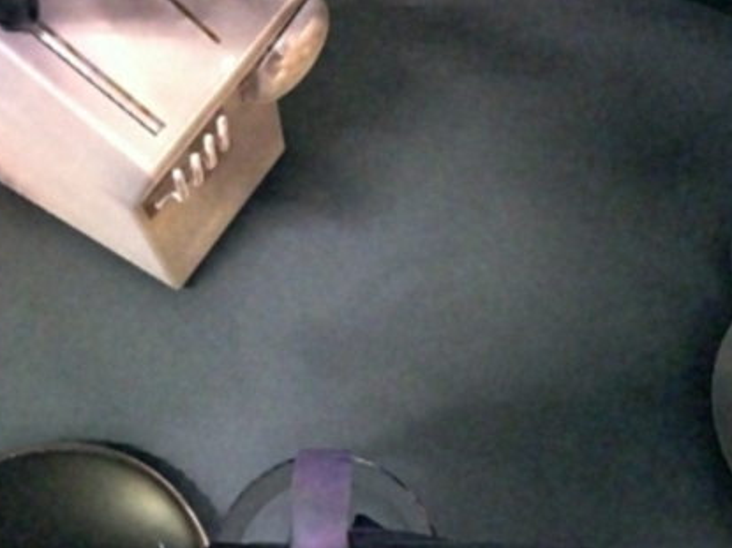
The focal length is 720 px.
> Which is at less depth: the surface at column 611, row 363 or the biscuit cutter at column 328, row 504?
the biscuit cutter at column 328, row 504
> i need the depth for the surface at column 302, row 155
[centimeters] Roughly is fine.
29 centimeters
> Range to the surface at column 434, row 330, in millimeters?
265 millimeters
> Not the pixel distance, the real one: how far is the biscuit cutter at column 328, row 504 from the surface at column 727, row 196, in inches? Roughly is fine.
9 inches
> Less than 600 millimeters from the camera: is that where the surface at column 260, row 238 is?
yes
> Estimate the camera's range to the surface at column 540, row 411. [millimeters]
254 millimeters
